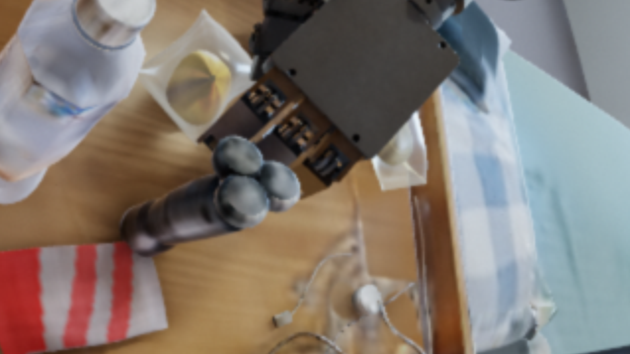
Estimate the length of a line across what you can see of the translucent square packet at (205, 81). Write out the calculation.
Physical size ~ 6.4 cm
Endpoints: (171, 44), (227, 105)
Apparent size = sqrt((227 - 171)**2 + (105 - 44)**2) = 83 px
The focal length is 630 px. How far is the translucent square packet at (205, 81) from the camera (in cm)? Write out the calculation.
Distance = focal length * physical size / apparent size = 630 * 6.4 / 83 = 48.6 cm
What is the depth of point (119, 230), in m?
0.420
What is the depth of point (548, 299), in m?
0.955
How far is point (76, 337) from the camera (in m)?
0.362
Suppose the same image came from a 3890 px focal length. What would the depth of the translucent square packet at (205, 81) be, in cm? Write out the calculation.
Distance = focal length * physical size / apparent size = 3890 * 6.4 / 83 = 300.0 cm
